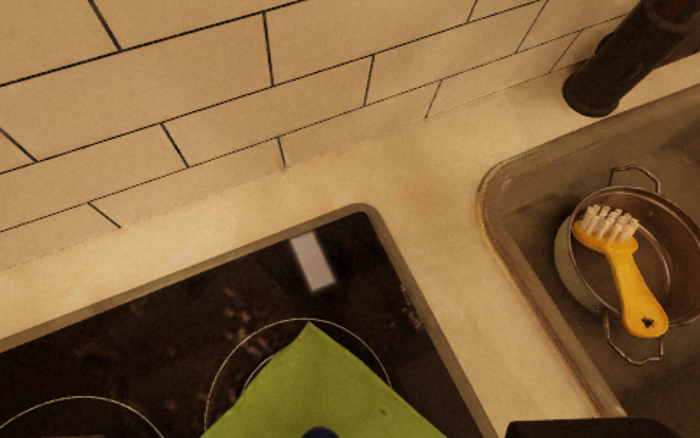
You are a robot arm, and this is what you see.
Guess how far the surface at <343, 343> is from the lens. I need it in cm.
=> About 19.7 centimetres.
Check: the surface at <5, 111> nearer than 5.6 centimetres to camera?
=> No.
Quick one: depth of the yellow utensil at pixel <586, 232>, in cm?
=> About 28.8 centimetres.
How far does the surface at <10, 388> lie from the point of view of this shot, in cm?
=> About 17.2 centimetres.
